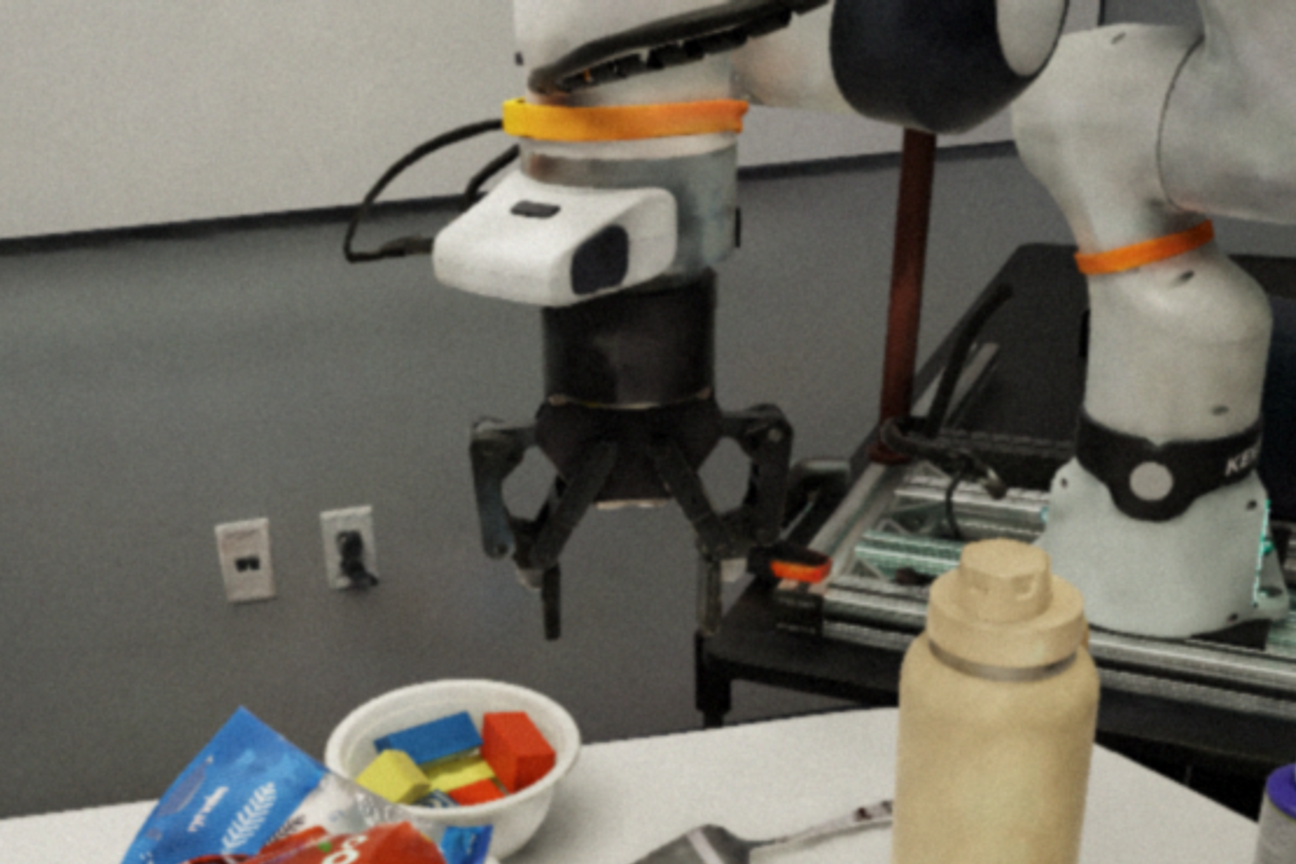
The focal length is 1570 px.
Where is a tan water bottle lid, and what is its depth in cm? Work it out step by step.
Pixel: (1000, 629)
Edges: (927, 603), (1082, 603)
Size in pixels = 1082 - 927 = 155 px
Actual size ≈ 6.9 cm
Depth = focal length · actual size / size in pixels = 1570 · 6.9 / 155 = 69.9 cm
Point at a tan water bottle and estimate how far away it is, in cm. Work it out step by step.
Pixel: (972, 732)
Edges: (892, 832), (1080, 849)
Size in pixels = √((1080 - 892)² + (849 - 832)²) = 189 px
Actual size ≈ 8.8 cm
Depth = focal length · actual size / size in pixels = 1570 · 8.8 / 189 = 73.1 cm
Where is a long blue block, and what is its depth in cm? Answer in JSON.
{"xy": [437, 739], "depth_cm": 99.0}
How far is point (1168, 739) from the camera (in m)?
1.026
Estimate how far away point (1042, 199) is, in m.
2.120
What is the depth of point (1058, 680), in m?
0.717
